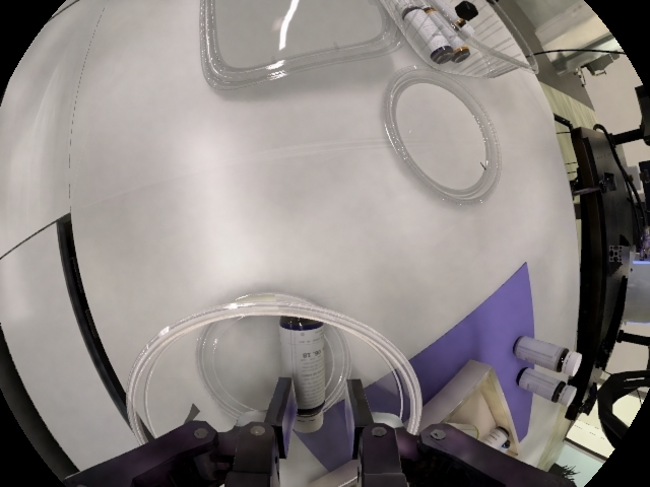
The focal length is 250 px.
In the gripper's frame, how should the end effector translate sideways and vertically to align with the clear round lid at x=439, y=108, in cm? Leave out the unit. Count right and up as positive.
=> [9.4, 18.6]
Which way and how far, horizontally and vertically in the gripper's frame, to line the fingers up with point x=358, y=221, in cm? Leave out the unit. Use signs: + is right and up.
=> [2.2, 8.9]
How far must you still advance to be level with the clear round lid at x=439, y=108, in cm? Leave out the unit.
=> 5.5
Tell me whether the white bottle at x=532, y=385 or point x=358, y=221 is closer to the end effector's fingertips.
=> point x=358, y=221
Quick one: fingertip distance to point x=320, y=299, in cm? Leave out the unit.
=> 5.6
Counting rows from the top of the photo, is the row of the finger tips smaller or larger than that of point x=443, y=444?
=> smaller
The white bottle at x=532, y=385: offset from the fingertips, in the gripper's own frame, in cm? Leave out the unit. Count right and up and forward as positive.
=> [22.6, -7.7, 5.9]
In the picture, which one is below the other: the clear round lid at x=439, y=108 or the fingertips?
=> the fingertips
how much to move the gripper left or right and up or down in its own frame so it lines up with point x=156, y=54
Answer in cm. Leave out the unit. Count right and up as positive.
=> [-12.9, 22.2]
